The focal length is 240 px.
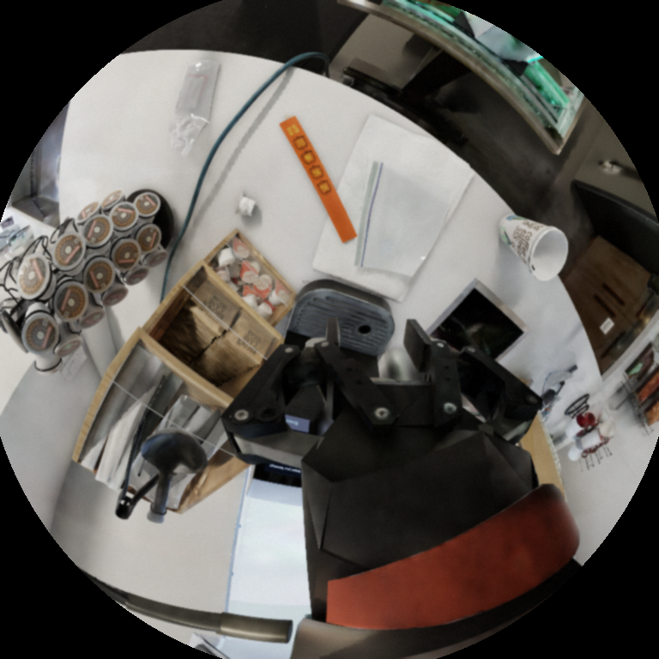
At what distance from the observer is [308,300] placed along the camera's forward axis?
0.42 m

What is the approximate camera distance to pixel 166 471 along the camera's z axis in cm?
18.1

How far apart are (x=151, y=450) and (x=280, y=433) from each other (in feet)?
0.65

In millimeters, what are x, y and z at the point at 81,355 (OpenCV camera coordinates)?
(-742, 78, 432)

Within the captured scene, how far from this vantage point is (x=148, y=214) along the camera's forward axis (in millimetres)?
278

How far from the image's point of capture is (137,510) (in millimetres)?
432

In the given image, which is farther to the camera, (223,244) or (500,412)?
(223,244)

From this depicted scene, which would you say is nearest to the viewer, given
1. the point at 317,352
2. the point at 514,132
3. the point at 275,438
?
the point at 275,438

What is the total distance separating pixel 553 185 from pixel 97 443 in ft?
6.75

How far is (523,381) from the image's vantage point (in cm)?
57.7

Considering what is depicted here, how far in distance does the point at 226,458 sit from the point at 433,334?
1.616 feet

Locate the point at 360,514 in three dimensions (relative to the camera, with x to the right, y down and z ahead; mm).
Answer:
(6, 36, 37)

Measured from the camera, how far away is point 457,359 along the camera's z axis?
11.9 cm

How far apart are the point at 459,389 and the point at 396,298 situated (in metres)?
0.38

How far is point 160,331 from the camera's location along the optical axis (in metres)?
0.34

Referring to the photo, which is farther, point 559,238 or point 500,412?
point 559,238

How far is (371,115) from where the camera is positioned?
0.781 feet

